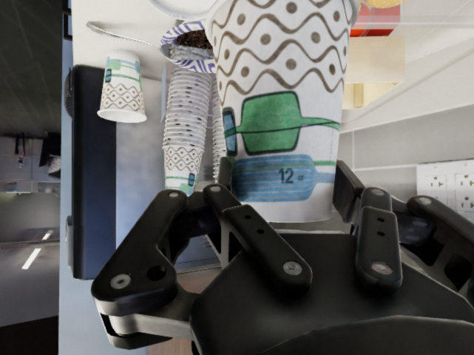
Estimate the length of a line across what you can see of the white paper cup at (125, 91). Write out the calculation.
Physical size ≈ 13.4 cm
Opposite edges: (121, 121), (132, 53)
Size in the image = √((132 - 121)² + (121 - 53)²) = 69 px
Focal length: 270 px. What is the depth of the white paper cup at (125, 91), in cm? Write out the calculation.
Depth = focal length · physical size / size in the image = 270 · 13.4 / 69 = 52.4 cm
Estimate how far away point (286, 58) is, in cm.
12.7
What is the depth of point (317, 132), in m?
0.13
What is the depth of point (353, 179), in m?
0.14
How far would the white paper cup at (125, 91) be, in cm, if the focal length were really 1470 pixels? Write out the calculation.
Depth = focal length · physical size / size in the image = 1470 · 13.4 / 69 = 285.5 cm
